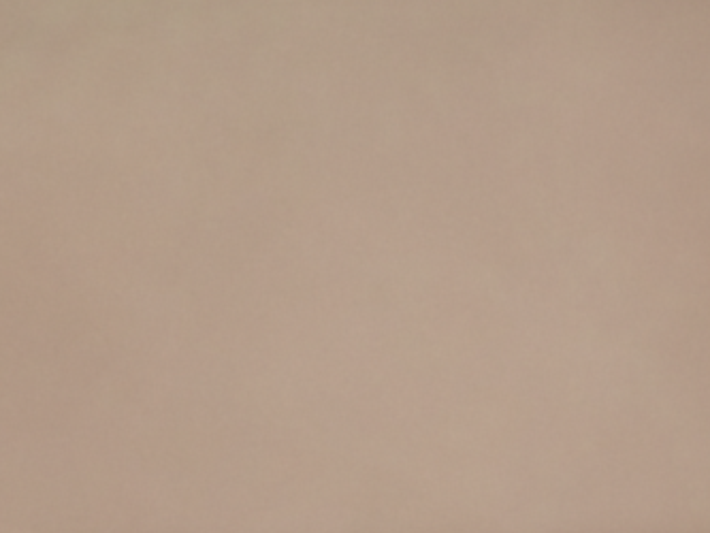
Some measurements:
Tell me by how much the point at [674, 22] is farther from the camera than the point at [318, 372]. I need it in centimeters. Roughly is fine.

5 cm

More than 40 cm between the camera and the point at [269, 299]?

No

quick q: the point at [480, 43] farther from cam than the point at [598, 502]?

Yes

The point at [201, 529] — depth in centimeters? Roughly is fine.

23 cm

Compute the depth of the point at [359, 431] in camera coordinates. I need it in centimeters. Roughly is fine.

24 cm

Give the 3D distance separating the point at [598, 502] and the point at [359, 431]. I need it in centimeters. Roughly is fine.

4 cm

